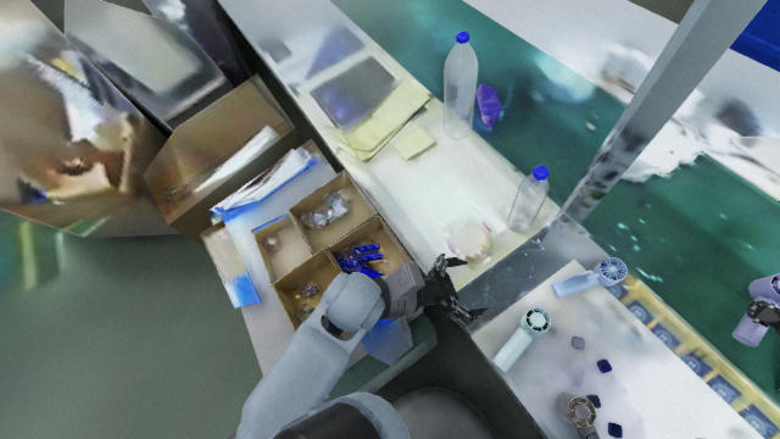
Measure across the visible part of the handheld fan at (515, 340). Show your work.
Physical size: about 15.7 cm
Opposite edges: (494, 363), (545, 311)
Size in the image = sqrt((545 - 494)^2 + (363 - 311)^2) = 73 px
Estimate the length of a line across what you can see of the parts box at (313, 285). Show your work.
Physical size: about 16.7 cm
Opposite edges: (283, 308), (338, 268)
Size in the image = sqrt((338 - 283)^2 + (308 - 268)^2) = 68 px
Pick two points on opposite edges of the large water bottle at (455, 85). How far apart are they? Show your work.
Physical size: about 8.3 cm
Opposite edges: (443, 85), (476, 85)
Size in the image = 476 - 443 = 33 px
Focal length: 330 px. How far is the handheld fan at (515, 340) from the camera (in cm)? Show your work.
Distance from the camera = focal length * physical size / size in the image = 330 * 15.7 / 73 = 71.0 cm
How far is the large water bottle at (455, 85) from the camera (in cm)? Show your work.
Distance from the camera = focal length * physical size / size in the image = 330 * 8.3 / 33 = 83.0 cm
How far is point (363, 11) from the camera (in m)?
1.40
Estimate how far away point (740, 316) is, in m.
0.71
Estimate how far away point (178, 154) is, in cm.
134.2
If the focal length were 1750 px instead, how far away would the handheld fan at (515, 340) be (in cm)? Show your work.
Distance from the camera = focal length * physical size / size in the image = 1750 * 15.7 / 73 = 376.4 cm
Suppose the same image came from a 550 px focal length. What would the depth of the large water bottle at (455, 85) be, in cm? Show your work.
Distance from the camera = focal length * physical size / size in the image = 550 * 8.3 / 33 = 138.3 cm
